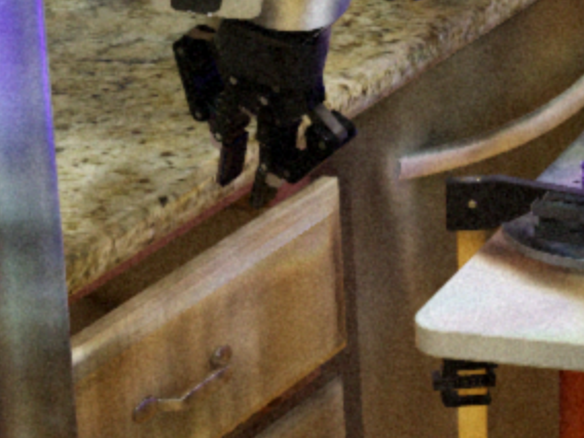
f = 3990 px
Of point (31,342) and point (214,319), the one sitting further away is point (214,319).
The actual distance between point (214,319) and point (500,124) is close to 0.48 m.
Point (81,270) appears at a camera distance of 2.58 m.
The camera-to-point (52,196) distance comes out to 2.30 m.
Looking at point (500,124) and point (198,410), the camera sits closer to point (198,410).
